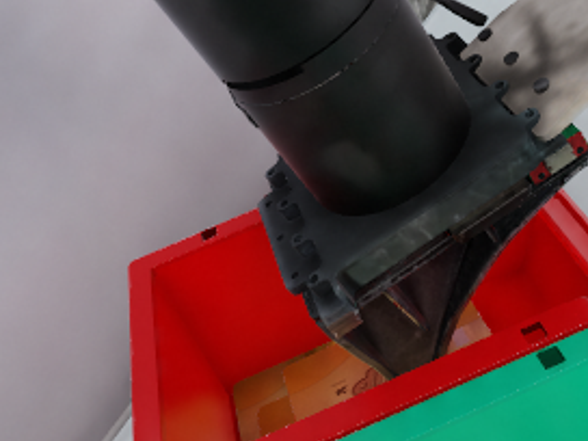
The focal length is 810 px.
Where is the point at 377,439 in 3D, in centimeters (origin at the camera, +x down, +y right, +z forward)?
(5.9, 2.3, 22.5)

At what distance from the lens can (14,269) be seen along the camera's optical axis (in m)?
0.398

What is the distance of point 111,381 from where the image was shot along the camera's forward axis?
1.489ft

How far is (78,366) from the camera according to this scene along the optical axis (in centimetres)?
43.5

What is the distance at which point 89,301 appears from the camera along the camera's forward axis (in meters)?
0.436

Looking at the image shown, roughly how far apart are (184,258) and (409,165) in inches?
4.96

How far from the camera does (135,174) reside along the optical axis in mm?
450

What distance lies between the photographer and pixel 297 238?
9.96 inches

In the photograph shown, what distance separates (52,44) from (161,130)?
8.2 cm

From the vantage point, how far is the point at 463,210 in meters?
0.230

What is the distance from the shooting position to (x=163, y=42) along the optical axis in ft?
1.495

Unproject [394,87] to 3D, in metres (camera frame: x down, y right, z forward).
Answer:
(-0.036, 0.027, 0.213)

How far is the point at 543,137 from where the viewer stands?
0.225 m

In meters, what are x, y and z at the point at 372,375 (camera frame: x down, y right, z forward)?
(0.062, 0.033, 0.334)

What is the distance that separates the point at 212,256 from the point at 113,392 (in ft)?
0.541

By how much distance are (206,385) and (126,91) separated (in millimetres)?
178
